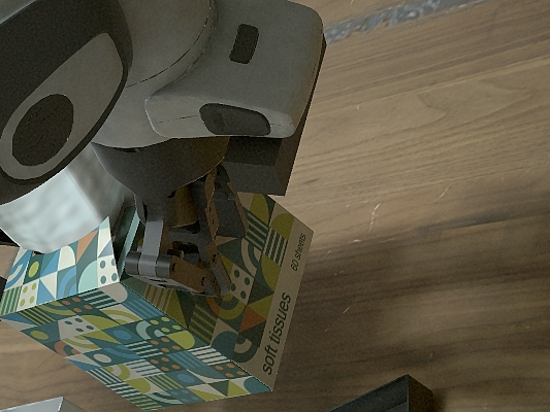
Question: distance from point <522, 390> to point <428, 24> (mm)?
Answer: I get 337 mm.

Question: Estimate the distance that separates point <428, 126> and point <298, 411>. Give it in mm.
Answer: Around 208 mm.

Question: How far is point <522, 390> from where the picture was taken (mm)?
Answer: It's about 872 mm away.

